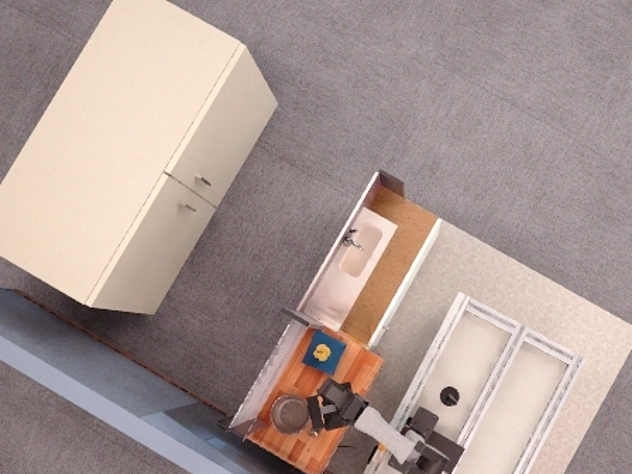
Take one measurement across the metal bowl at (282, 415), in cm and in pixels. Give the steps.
Actual size ≈ 11.9 cm
Opposite edges: (290, 393), (290, 434)
Size in the image = 434 − 393 = 41 px
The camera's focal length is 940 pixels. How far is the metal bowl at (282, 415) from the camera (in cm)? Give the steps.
Distance from the camera = focal length × actual size ÷ size in the image = 940 × 11.9 ÷ 41 = 272.8 cm
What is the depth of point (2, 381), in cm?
341.7
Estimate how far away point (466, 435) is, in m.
2.820
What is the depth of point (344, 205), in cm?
345.1
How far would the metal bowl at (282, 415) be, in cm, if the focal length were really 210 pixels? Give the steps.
Distance from the camera = focal length × actual size ÷ size in the image = 210 × 11.9 ÷ 41 = 61.0 cm
